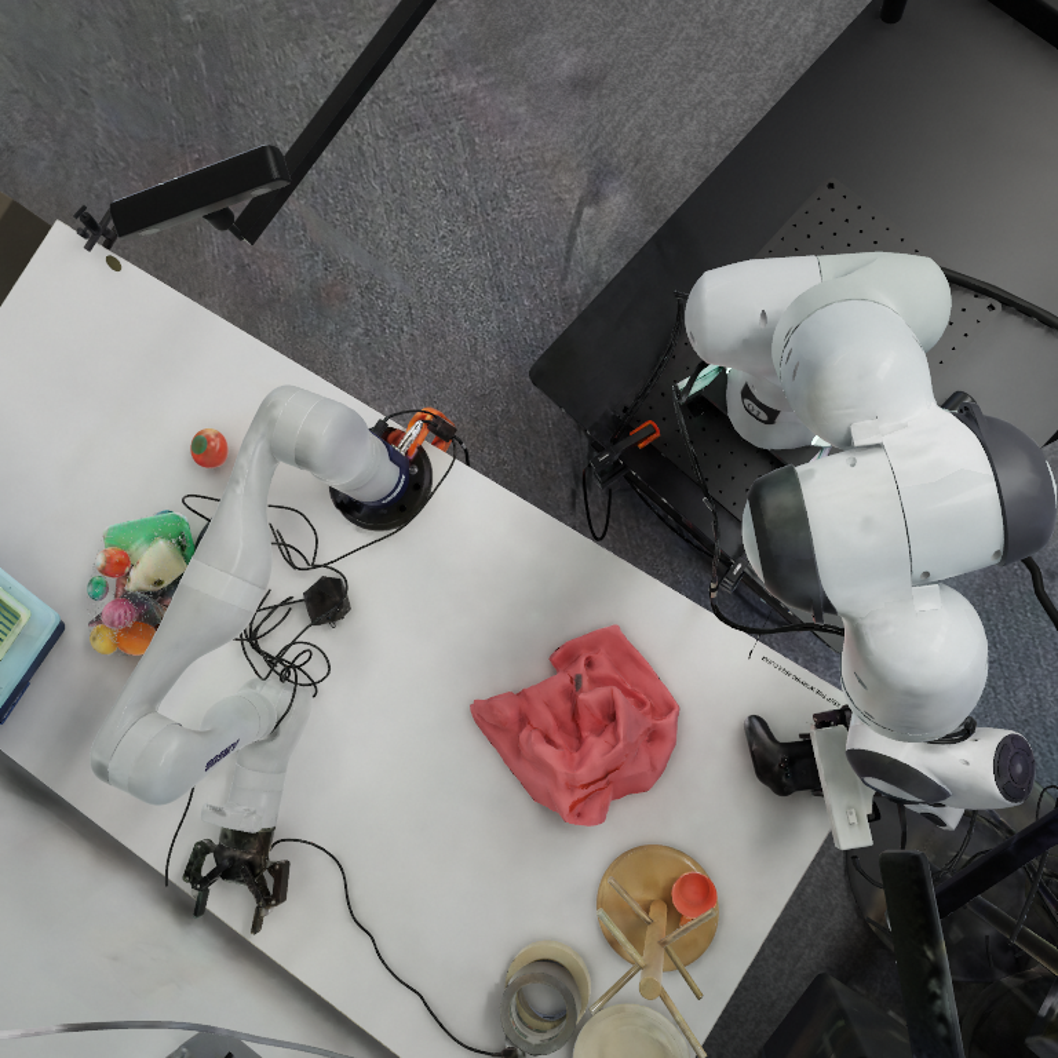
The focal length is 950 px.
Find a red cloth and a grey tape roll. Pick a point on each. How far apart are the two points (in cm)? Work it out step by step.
Red cloth: pixel (564, 733), depth: about 130.8 cm
Grey tape roll: pixel (532, 1044), depth: about 124.5 cm
Offset in the image plane: about 39.5 cm
Depth offset = 130.8 - 124.5 = 6.3 cm
Total distance = sqrt(offset in the image plane^2 + depth offset^2) = sqrt(39.5^2 + 6.3^2) = 40.0 cm
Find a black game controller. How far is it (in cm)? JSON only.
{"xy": [768, 762], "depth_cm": 127.2}
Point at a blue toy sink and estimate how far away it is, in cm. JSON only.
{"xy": [14, 667], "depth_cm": 140.4}
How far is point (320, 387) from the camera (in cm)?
150.1
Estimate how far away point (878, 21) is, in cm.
138.8
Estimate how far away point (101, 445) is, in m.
1.548
